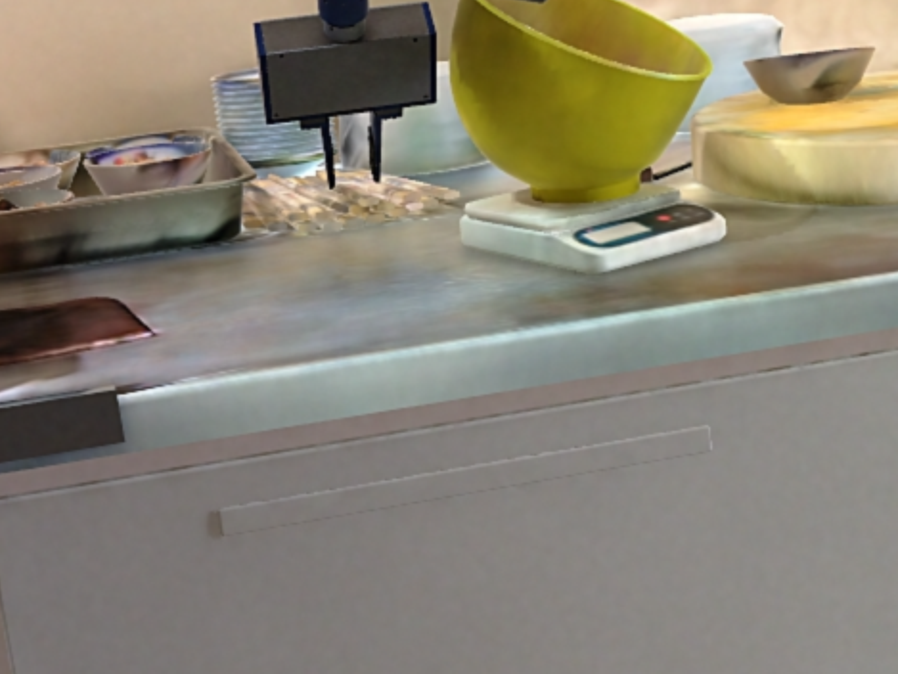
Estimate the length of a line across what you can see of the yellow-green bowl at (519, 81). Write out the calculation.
True span ≈ 19.3 cm
Edges: (453, 26), (666, 149)
Apparent span = √((666 - 453)² + (149 - 26)²) = 246 px
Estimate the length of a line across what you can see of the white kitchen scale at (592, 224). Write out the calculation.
True span ≈ 21.5 cm
Edges: (461, 234), (725, 225)
Apparent span = √((725 - 461)² + (234 - 225)²) = 264 px
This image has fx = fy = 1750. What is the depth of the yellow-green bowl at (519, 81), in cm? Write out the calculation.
Distance = focal length × true span / apparent span = 1750 × 19.3 / 246 = 137.3 cm
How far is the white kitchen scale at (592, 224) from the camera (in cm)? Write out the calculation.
Distance = focal length × true span / apparent span = 1750 × 21.5 / 264 = 142.5 cm
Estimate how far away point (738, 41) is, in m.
1.872
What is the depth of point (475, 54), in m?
1.348
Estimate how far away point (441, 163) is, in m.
1.815
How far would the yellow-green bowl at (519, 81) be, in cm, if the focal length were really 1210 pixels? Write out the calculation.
Distance = focal length × true span / apparent span = 1210 × 19.3 / 246 = 94.9 cm
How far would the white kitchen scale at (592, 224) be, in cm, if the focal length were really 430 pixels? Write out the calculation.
Distance = focal length × true span / apparent span = 430 × 21.5 / 264 = 35.0 cm
